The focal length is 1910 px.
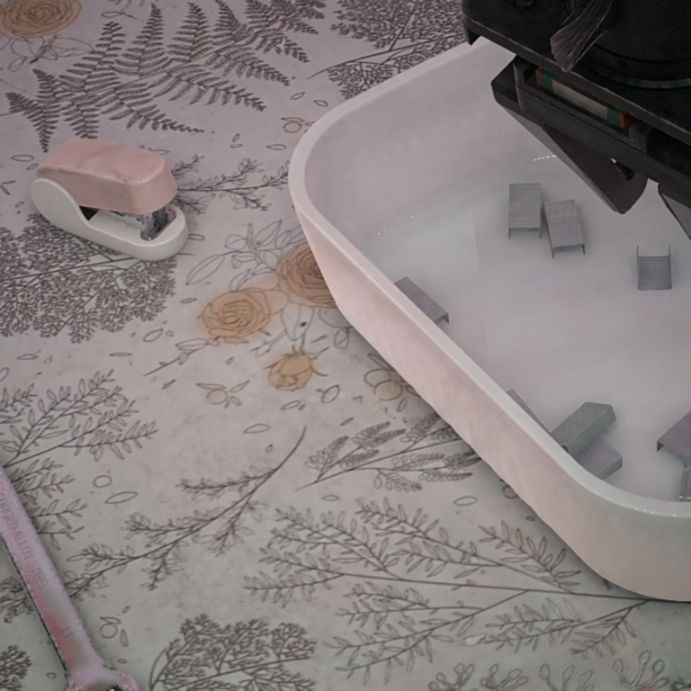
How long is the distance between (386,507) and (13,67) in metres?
0.324

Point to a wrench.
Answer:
[34,581]

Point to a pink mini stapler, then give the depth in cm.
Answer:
[77,180], 76.8 cm

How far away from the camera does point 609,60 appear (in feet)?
1.678

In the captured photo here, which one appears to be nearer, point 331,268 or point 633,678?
point 633,678

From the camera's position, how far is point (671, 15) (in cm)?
48.8

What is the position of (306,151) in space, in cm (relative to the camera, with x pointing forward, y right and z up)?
(71.0, -1.5, 7.2)

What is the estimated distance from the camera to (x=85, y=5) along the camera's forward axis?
2.979 feet

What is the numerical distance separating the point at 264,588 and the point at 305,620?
2.0cm

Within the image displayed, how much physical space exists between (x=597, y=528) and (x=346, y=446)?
126mm

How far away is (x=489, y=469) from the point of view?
26.77 inches

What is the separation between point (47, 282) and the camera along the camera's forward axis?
2.538 ft

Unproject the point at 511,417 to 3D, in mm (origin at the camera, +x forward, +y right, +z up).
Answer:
(606, 53, -23)

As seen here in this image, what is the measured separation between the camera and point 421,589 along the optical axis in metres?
0.646

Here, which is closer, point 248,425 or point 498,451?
point 498,451

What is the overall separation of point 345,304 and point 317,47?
0.199 m

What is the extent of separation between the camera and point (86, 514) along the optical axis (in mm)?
684

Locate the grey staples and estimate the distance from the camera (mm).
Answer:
[584, 425], 671 mm

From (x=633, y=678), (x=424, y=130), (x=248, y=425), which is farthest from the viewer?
(x=424, y=130)

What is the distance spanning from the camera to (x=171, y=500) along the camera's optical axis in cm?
68.5
